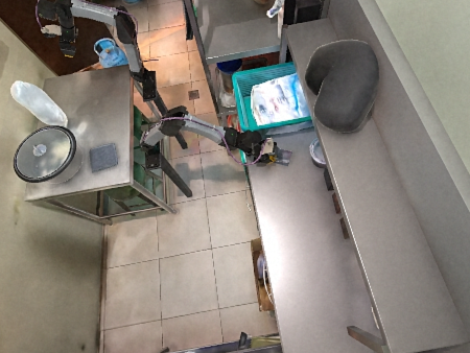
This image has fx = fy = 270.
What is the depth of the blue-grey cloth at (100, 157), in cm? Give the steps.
Real span ≈ 14.6 cm
Endpoints: (89, 160), (116, 154)
Span in pixels = √((116 - 89)² + (160 - 154)²) = 28 px
Distance from the camera = focal length × real span / span in pixels = 270 × 14.6 / 28 = 140.8 cm
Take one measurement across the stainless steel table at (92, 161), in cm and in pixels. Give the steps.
Real span ≈ 101.7 cm
Endpoints: (77, 73), (103, 223)
Span in pixels = √((103 - 77)² + (223 - 73)²) = 152 px
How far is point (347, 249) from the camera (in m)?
1.12
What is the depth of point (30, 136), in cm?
138.0
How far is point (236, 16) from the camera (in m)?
1.38
